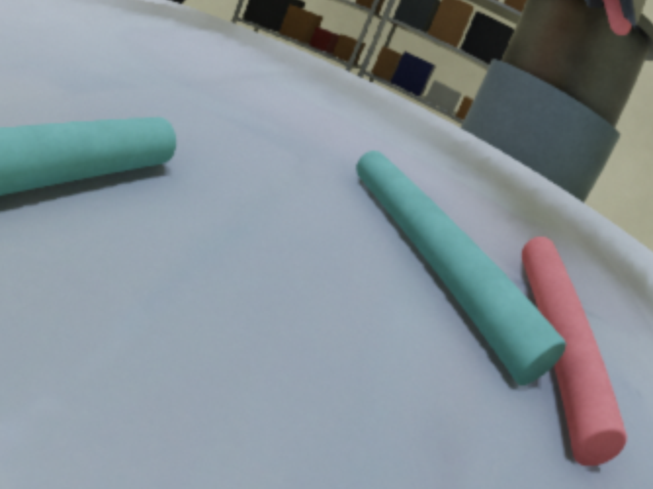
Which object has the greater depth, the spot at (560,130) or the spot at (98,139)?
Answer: the spot at (560,130)
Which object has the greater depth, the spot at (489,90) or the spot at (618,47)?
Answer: the spot at (489,90)
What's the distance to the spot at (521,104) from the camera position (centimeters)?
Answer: 39.0 cm
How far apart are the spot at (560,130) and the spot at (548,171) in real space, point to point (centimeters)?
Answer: 4.2 cm
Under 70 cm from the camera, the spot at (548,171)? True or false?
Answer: true
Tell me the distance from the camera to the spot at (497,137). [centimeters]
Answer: 41.3 cm
